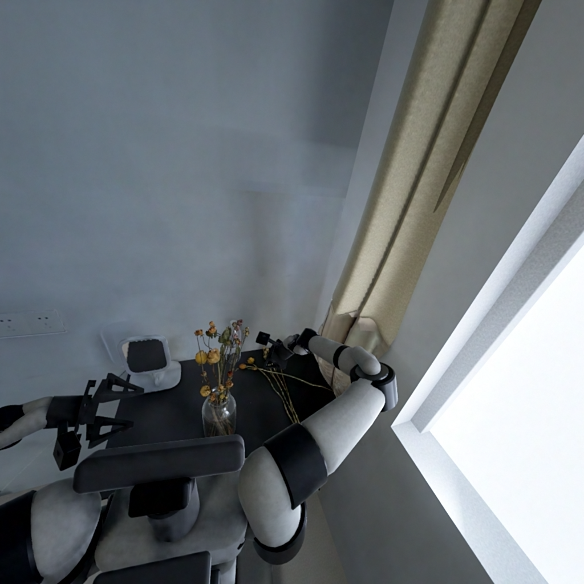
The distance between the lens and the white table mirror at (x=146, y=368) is 86.5 centimeters.
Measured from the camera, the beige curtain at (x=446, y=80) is 44.6 centimeters away.
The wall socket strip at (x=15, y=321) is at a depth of 74.1 centimeters.
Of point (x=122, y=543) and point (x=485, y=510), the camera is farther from point (x=485, y=510).
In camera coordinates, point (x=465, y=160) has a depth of 48.8 centimeters.
